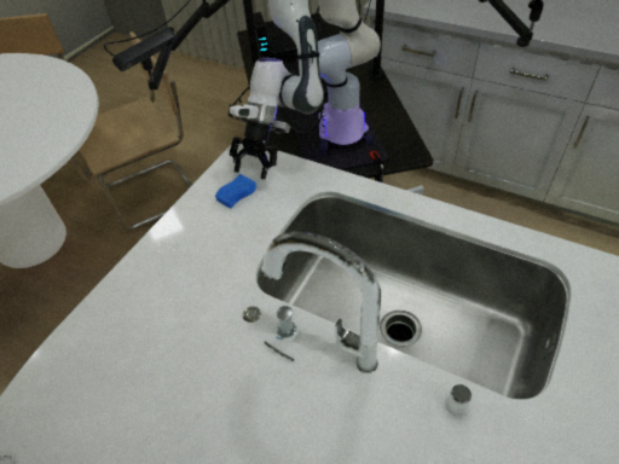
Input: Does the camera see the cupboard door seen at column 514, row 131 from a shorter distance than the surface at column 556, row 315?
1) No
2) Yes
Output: 1
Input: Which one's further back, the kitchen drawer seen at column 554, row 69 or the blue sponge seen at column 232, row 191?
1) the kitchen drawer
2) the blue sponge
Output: 1
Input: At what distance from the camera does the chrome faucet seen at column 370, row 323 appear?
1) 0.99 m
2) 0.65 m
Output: 1
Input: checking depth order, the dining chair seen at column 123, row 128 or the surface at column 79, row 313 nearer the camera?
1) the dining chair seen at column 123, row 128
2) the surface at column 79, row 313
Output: 2
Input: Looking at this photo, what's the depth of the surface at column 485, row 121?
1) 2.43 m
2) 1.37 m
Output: 1
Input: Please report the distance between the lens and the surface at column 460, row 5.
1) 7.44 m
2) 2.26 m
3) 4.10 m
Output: 2
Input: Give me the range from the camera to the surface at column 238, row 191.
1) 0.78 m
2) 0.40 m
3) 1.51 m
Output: 3
